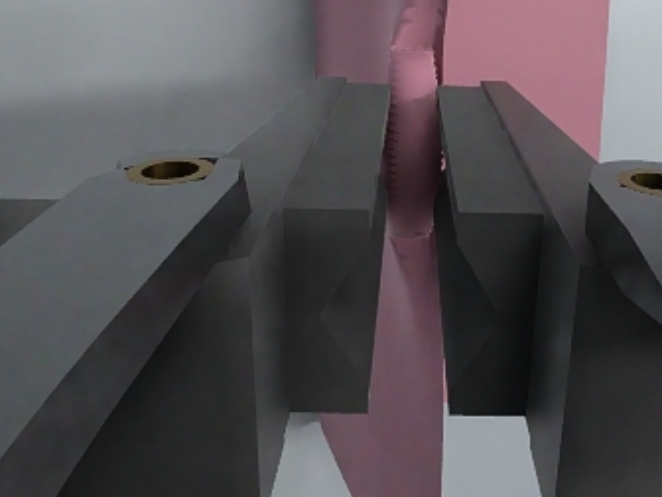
**Question:** Estimate how far from the lens the spot at 198,16 is.
**Answer:** Around 195mm.

**Question:** How far back from the lens is the spot at 4,190?
**Answer:** Approximately 206mm.

**Question:** the depth at the spot at 294,24?
**Answer:** That's 199mm.

**Question:** Check: the spot at 408,352 nearer than 60mm to camera? (yes/no)
**Answer:** No.

**Question:** Is the spot at 406,85 nearer the camera than the spot at 361,474, or is it the reverse?
**Answer:** Looks like the spot at 406,85.

**Question:** Camera distance of the spot at 105,146?
**Answer:** Looks like 205mm.

